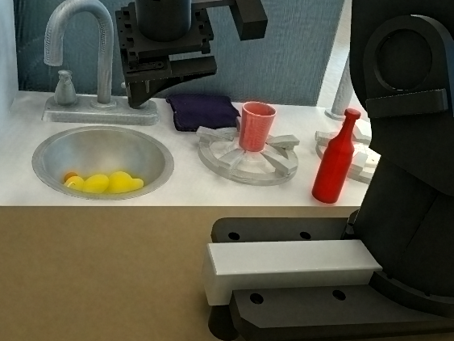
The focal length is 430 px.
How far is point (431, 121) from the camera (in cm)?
16.4
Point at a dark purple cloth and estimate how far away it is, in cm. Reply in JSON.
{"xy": [219, 111], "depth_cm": 65.7}
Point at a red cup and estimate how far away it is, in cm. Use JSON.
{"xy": [254, 124], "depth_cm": 52.8}
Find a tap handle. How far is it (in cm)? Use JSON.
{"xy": [64, 84], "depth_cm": 57.8}
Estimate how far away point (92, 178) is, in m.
0.51
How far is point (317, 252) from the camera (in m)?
0.21
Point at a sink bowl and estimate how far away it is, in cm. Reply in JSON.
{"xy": [154, 162], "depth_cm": 55.7}
